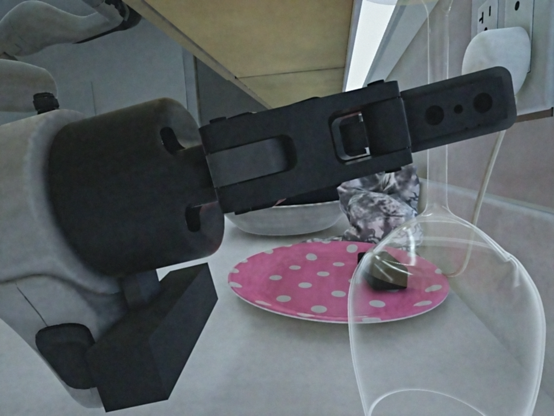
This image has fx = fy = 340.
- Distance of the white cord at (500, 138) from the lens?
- roughly 224 millimetres
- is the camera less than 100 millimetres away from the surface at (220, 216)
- no
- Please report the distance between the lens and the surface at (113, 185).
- roughly 122 millimetres
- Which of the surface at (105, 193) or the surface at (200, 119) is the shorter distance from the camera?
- the surface at (105, 193)
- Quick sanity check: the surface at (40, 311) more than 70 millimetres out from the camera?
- yes
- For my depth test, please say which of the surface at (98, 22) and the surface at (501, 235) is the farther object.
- the surface at (98, 22)
